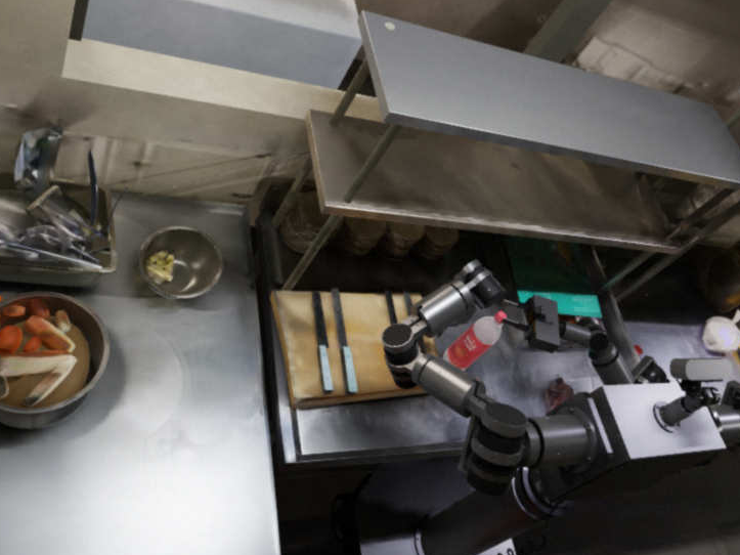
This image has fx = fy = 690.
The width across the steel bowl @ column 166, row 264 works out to 0.2 meters.
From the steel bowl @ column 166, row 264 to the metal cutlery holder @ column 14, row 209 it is 0.4 meters.
